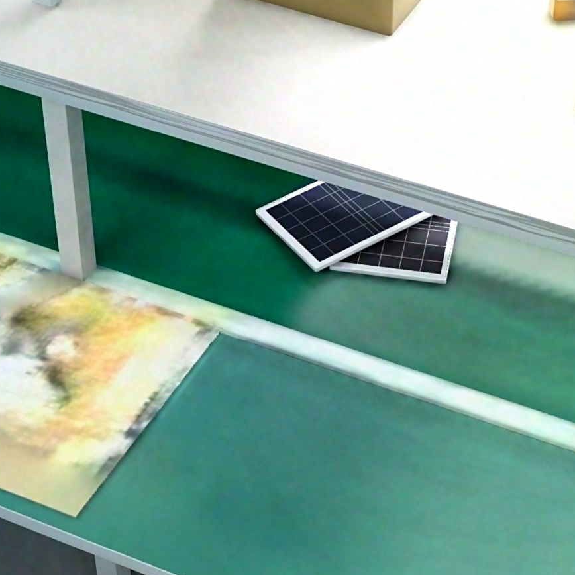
Measure how much further back point (36,127) is relative to the small block at pixel (562,8). A rough figure will do. Use a full sentence.

Along the viewing axis, point (36,127) lies beyond the small block at pixel (562,8) by 0.6 meters.

How far is point (422,413) from where the picture was taken? A rough figure will do. Use a full sentence.

The distance between the camera and point (422,413) comes out to 2.1 meters.

Next, the distance between the small block at pixel (562,8) and point (489,246). A rough figure will do. Use a full sentence.

The small block at pixel (562,8) and point (489,246) are 0.5 meters apart.

Give an estimate of the distance between point (231,64) and point (422,413). A rough figure will do. Use a full sentence.

The estimated distance from point (422,413) to point (231,64) is 0.5 meters.

Estimate the distance between the camera and point (231,64). A rough figure will do. Use a full sentence.

The camera sees point (231,64) at a depth of 1.9 meters.

what is distance of point (568,458) to the camera
A rough figure will do. Use a full sentence.

Point (568,458) appears at a camera distance of 2.1 meters.

Now find how far point (123,412) is from point (568,458). A rough figure will do. Use a full sentence.

As the crow flies, point (568,458) to point (123,412) is 0.6 meters.

Depth reading at point (489,246)? A rough figure will do. Use a full sentence.

The z-distance from the camera to point (489,246) is 2.4 meters.

